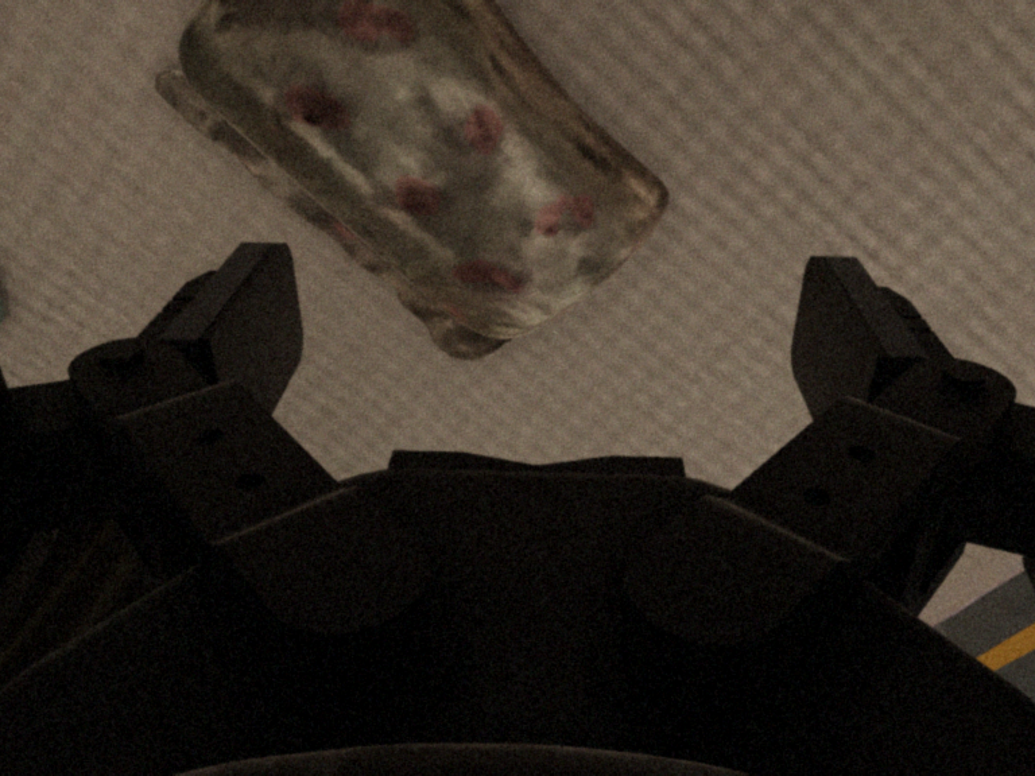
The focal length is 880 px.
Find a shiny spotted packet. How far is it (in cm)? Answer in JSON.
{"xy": [462, 202], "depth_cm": 26.9}
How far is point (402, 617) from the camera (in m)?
0.062
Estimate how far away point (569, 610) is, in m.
0.073
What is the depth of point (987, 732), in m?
0.064
